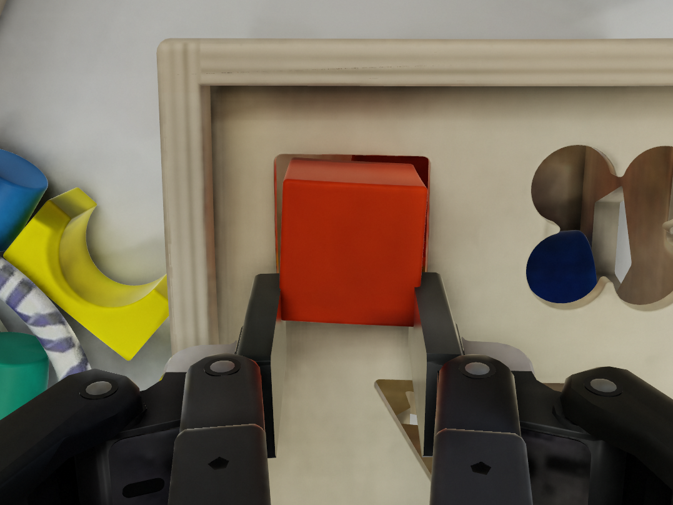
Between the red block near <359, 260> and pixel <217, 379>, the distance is 0.045m.
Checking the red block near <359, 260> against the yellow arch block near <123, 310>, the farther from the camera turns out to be the yellow arch block.
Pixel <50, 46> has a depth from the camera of 0.293m.
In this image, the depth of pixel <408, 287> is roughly 0.157m.
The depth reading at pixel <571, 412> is 0.117m.
